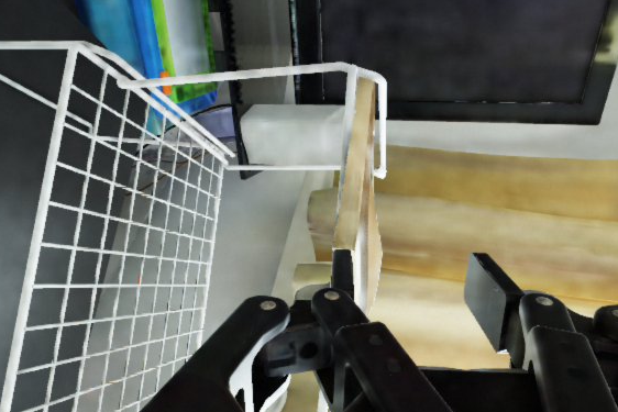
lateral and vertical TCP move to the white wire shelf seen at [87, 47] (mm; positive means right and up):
(-205, 101)
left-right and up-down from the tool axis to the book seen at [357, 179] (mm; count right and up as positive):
(-17, 26)
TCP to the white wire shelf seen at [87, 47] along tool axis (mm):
155
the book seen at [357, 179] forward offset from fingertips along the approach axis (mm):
61
